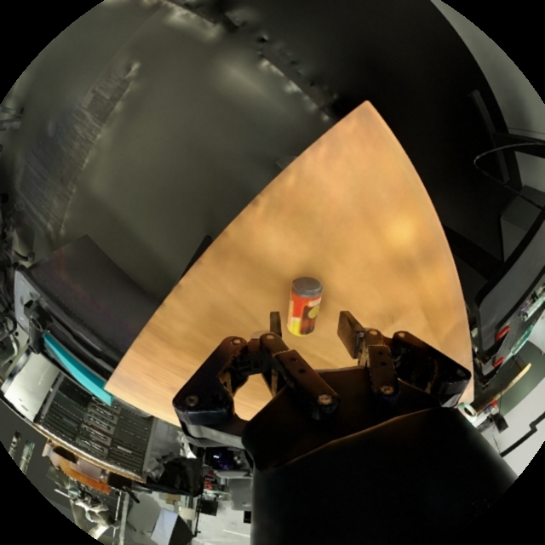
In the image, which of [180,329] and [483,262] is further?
[483,262]

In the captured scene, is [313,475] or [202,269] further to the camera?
[202,269]

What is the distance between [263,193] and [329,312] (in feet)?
0.44

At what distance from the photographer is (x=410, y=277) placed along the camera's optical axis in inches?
7.96

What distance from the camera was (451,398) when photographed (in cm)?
6.9

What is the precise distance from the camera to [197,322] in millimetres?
219

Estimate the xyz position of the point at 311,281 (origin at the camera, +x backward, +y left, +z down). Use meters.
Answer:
(-0.186, -0.033, 0.008)

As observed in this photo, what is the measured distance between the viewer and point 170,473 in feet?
3.29

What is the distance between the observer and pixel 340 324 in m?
0.16

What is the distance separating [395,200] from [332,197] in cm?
5.9

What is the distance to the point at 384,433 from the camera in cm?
3.3

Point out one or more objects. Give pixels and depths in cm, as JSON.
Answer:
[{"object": "small cylinder", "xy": [297, 317], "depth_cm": 18.7}]

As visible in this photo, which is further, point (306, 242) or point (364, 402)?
point (306, 242)

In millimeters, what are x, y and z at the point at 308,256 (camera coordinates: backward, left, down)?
(-186, -31, -13)

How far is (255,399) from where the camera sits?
0.31 metres

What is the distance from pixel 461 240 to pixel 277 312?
2.581ft

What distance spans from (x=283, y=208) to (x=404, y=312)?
0.19 metres

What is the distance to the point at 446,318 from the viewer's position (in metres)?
0.24
